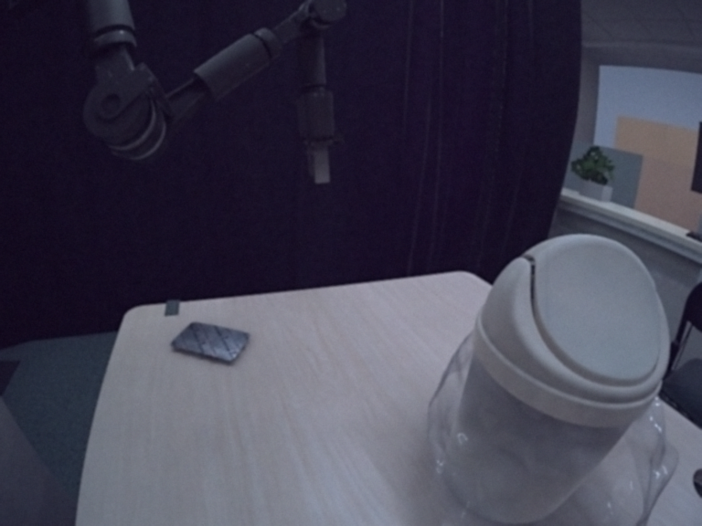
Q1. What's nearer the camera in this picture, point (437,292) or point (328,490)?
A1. point (328,490)

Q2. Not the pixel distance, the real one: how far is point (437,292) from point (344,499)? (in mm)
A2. 390 mm

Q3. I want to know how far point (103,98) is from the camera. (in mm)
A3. 269 mm

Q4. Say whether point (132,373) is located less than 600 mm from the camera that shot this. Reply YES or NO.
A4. YES

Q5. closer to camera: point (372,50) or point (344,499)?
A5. point (344,499)

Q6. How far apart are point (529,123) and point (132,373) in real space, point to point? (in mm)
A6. 1645 mm

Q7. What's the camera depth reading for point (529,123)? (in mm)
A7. 1319 mm

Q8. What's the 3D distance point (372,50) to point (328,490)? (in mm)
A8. 1518 mm

